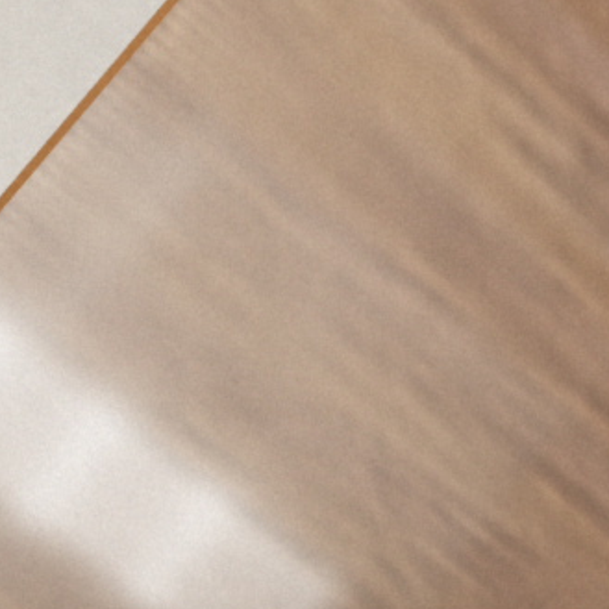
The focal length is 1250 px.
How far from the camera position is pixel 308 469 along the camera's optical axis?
170mm

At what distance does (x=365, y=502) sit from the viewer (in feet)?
0.561

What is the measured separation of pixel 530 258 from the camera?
0.178m

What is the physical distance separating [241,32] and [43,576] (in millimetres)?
77

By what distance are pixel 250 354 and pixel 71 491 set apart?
0.097 ft

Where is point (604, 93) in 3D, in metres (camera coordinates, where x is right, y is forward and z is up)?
(0.043, 0.182, 0.030)

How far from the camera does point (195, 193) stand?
0.559 ft

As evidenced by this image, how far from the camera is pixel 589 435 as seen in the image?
17.7 cm

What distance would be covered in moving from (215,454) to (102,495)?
0.016m

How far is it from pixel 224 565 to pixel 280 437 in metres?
0.019

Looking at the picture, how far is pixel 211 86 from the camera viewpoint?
172 mm

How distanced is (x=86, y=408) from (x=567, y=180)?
7.4cm

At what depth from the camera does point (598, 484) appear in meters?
0.177

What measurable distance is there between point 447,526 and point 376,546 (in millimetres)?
10

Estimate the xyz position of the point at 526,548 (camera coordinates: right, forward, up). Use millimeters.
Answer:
(31, 174, -35)

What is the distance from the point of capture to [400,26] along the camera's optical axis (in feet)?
0.581

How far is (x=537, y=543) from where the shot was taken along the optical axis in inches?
6.88

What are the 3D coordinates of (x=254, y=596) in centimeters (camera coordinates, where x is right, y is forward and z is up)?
(-0.7, 16.7, -3.9)
